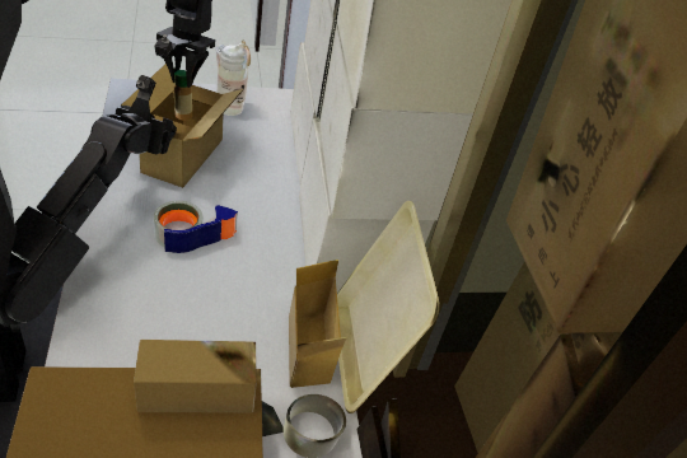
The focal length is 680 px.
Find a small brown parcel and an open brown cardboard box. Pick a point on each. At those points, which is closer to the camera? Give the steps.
Small brown parcel: pixel (188, 374), depth ≈ 90.0 cm
Open brown cardboard box: pixel (308, 336), depth ≈ 121.0 cm
Depths: 90.0 < 121.0
Answer: small brown parcel
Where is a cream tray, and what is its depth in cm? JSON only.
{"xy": [368, 303], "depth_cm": 117.4}
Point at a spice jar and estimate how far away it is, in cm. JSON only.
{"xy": [185, 104], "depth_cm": 141.5}
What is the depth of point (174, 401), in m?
0.919
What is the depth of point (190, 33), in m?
1.315
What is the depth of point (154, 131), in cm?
128.1
